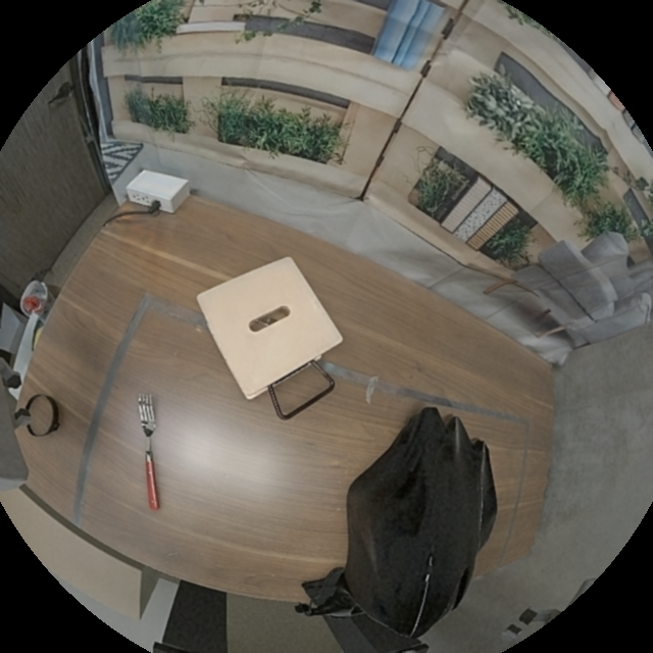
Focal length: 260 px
measured depth of the white power outlet box at 145,185: 0.396 m
nearest pick (the black cloth at 428,536, the surface at 128,261): the black cloth at 428,536
viewer distance to the light wooden box at 222,311: 0.309 m
estimated 3D distance, the light wooden box at 222,311 to the black cloth at 428,536: 0.416 m
the fork at 151,494 camera depth: 0.270 m
camera-to-surface at 454,360 distance: 0.548 m
the surface at 334,478 distance from lens: 0.383 m
